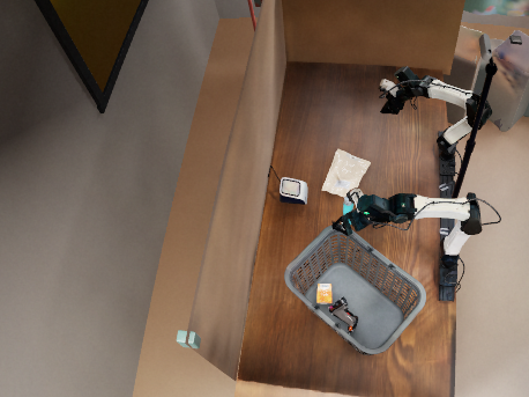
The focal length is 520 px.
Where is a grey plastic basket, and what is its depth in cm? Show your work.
Pixel: (373, 335)
Opposite edges: (306, 246), (404, 330)
Span in pixels = √((404 − 306)² + (330 − 246)²) = 129 px
Actual span ≈ 43.7 cm
Depth = focal length × actual span ÷ span in pixels = 520 × 43.7 ÷ 129 = 176.2 cm
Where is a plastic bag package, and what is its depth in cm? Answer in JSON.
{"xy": [336, 181], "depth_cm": 218.4}
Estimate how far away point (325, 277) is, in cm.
199.1
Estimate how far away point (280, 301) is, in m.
2.003
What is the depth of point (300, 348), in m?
1.909
